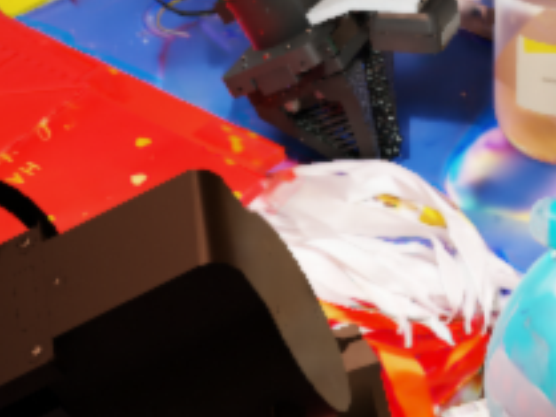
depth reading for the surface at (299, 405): 0.6 metres.
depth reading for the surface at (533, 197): 1.4 metres.
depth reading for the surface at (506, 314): 1.3 metres.
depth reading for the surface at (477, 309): 1.3 metres.
